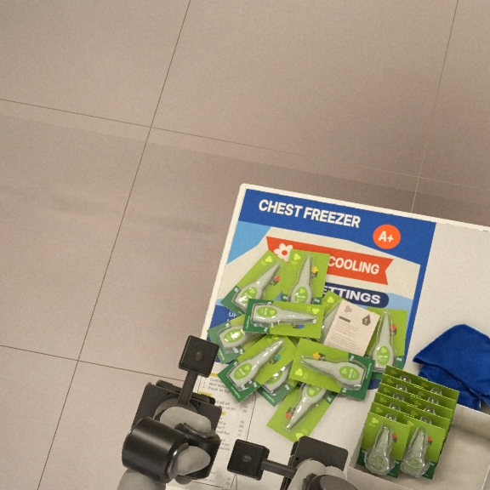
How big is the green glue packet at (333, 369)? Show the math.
Real size ≈ 11.4 cm
Edge pixels: (294, 357), (370, 380)
Size in the image = √((370 - 294)² + (380 - 357)²) = 79 px
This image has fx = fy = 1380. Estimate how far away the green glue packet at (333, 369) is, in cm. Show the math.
Depth = focal length × real size / size in the image = 1380 × 11.4 / 79 = 199.1 cm
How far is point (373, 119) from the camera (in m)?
3.209
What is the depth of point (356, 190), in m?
3.121
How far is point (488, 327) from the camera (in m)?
2.047
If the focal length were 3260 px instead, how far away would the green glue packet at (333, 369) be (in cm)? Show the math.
Depth = focal length × real size / size in the image = 3260 × 11.4 / 79 = 470.4 cm
